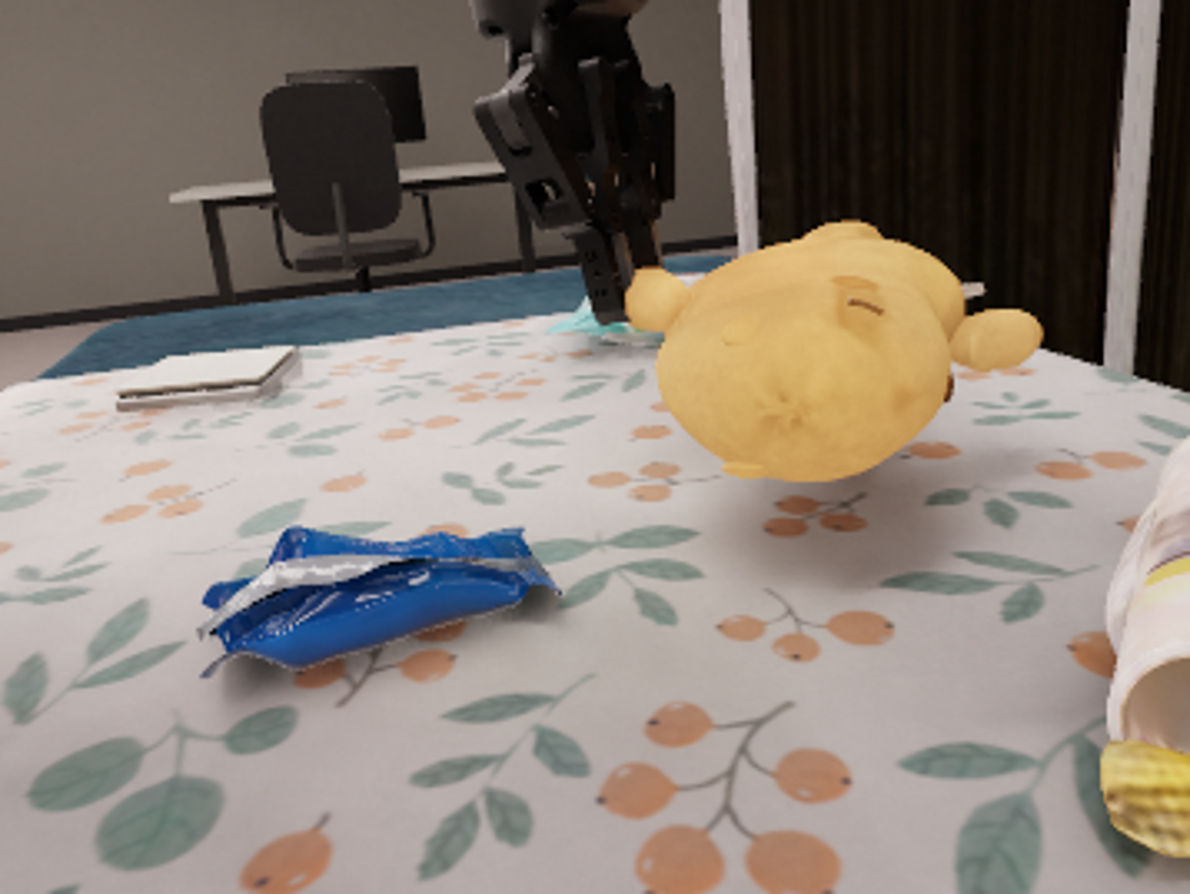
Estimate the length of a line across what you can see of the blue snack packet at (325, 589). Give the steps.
Real span: about 12.2 cm
Edges: (199, 626), (524, 531)
Span in the image = sqrt((524 - 199)^2 + (626 - 531)^2) = 339 px
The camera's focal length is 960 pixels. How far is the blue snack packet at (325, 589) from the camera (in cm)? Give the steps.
Depth = focal length * real span / span in the image = 960 * 12.2 / 339 = 34.5 cm
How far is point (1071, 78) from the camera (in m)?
1.231
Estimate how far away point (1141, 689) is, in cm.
25.1
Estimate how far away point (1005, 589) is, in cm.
33.8
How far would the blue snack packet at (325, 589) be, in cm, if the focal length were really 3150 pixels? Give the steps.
Depth = focal length * real span / span in the image = 3150 * 12.2 / 339 = 113.4 cm
